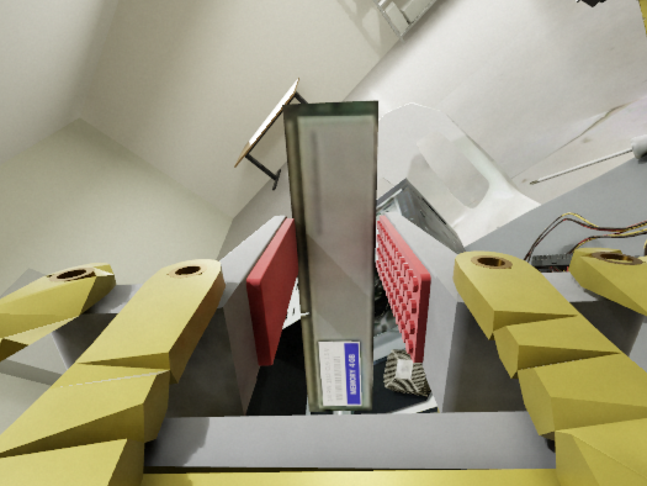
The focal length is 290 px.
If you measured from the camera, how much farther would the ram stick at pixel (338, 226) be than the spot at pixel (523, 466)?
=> 8.8 cm farther.
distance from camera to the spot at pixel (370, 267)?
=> The camera is 11.4 cm from the spot at pixel (370, 267).
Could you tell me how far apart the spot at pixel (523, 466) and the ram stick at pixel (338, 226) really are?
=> Estimated: 9.2 cm.
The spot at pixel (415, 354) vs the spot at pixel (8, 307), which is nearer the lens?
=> The spot at pixel (8, 307) is closer to the camera.
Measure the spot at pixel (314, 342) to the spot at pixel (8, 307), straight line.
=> My estimate is 10.0 cm.
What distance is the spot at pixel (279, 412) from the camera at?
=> The spot at pixel (279, 412) sits about 53.6 cm away.
